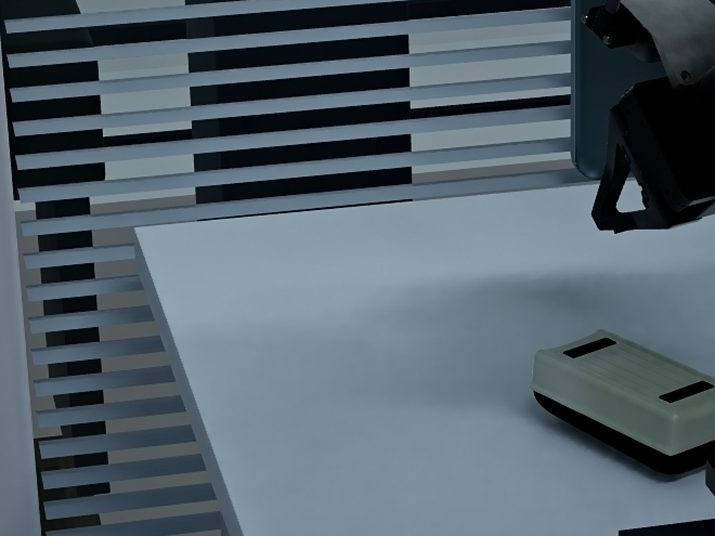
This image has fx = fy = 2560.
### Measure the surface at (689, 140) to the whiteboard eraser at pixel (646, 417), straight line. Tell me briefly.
Approximately 0.5 feet.

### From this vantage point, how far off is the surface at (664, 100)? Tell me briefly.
It's 4.1 feet away.

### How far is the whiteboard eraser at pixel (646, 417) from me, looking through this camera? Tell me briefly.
Around 4.2 feet.

